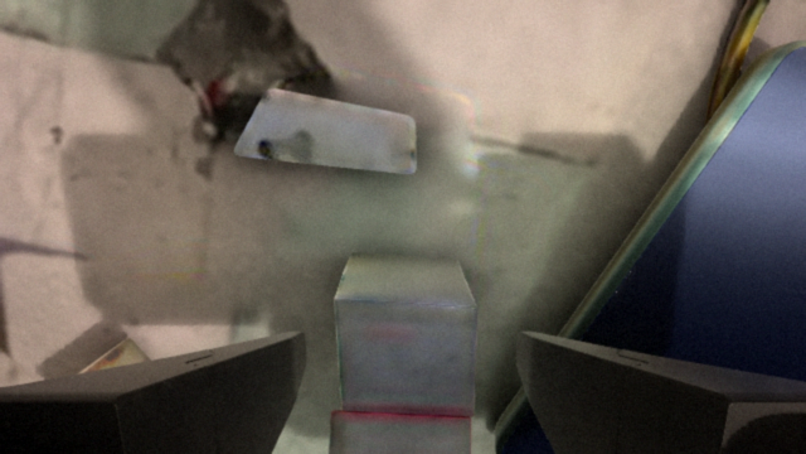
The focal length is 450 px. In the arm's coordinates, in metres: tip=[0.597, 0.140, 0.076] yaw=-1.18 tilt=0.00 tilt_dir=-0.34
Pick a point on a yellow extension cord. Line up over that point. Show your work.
Yellow extension cord: at (747, 14)
Going straight down, the gripper lands at: (409, 300)
Offset right in the picture ≈ 0.101 m
Offset up in the picture ≈ 0.093 m
Picture right, in the arm's axes = (cos(yaw), sin(yaw)) = (cos(-1.18), sin(-1.18)) = (0.381, -0.925)
Picture up, in the arm's axes = (-sin(yaw), cos(yaw)) = (0.925, 0.381)
Move = offset right × picture right + offset up × picture up = 0.101 × (0.381, -0.925) + 0.093 × (0.925, 0.381) = (0.125, -0.058) m
Goal = tip + move = (0.597, 0.140) + (0.125, -0.058) = (0.722, 0.082) m
Distance to move = √(0.125² + (-0.058)²) = 0.138 m
Lined up already (within 0.02 m)? 0.138 ≥ 0.02, so no
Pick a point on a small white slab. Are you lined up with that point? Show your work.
Small white slab: at (296, 114)
Going straight down, the gripper lands at: (409, 300)
Offset right in the picture ≈ -0.033 m
Offset up in the picture ≈ 0.065 m
Picture right, in the arm's axes = (cos(yaw), sin(yaw)) = (cos(-1.18), sin(-1.18)) = (0.381, -0.925)
Picture up, in the arm's axes = (-sin(yaw), cos(yaw)) = (0.925, 0.381)
Move = offset right × picture right + offset up × picture up = -0.033 × (0.381, -0.925) + 0.065 × (0.925, 0.381) = (0.048, 0.055) m
Goal = tip + move = (0.597, 0.140) + (0.048, 0.055) = (0.645, 0.195) m
Distance to move = √(0.048² + 0.055²) = 0.073 m
Lined up (within 0.02 m)? 0.073 ≥ 0.02, so no
